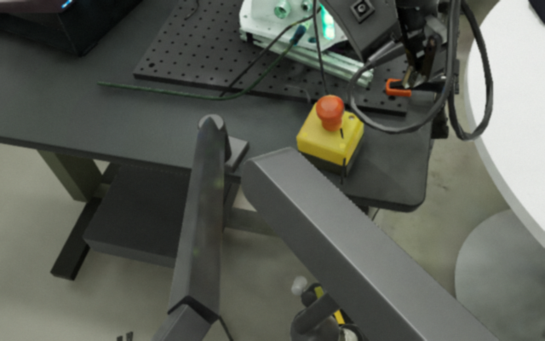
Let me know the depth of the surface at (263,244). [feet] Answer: 5 ft
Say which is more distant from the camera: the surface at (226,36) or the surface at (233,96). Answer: The surface at (226,36)
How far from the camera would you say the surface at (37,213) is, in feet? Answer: 5 ft
